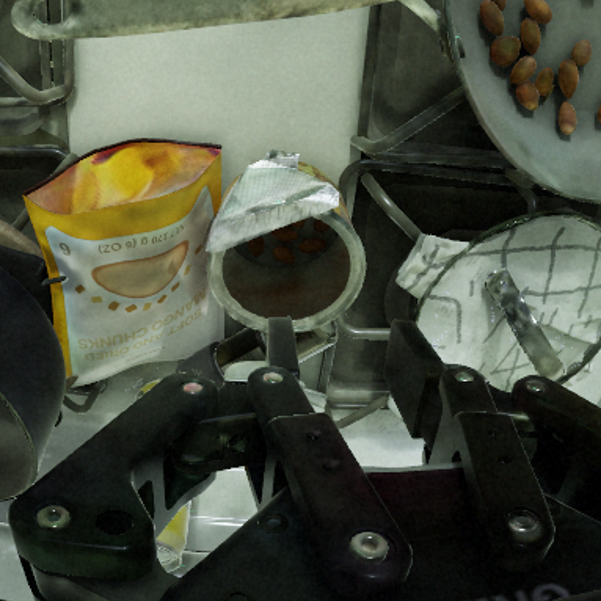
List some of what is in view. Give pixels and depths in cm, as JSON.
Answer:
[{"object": "grey frying pan", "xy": [578, 14], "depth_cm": 22.4}, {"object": "stove grate", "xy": [435, 157], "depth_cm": 30.3}, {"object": "dark cooking pot", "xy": [16, 378], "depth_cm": 23.9}, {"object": "open can", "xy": [258, 289], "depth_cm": 32.6}]

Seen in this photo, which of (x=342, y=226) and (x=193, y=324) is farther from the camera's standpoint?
(x=193, y=324)

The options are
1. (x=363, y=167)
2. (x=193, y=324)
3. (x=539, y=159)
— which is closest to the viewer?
(x=539, y=159)

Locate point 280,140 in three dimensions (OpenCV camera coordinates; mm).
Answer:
(-11, -96, 301)

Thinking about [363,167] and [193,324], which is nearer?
[363,167]

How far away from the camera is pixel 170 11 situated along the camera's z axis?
15.5cm

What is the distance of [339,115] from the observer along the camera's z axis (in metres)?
0.29

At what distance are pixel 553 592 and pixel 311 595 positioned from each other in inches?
1.45

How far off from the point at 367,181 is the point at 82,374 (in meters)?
0.23

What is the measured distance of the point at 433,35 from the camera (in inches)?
11.19

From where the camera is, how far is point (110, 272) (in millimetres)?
266

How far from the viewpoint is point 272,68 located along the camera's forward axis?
0.899 ft

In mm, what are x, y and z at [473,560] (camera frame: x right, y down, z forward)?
(28, 41, 73)

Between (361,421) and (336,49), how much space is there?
1.022ft

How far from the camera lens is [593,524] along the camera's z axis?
80 millimetres

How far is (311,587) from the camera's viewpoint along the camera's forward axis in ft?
0.22

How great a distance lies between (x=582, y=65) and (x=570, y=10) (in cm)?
3.1

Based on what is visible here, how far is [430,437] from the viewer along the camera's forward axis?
0.13 meters
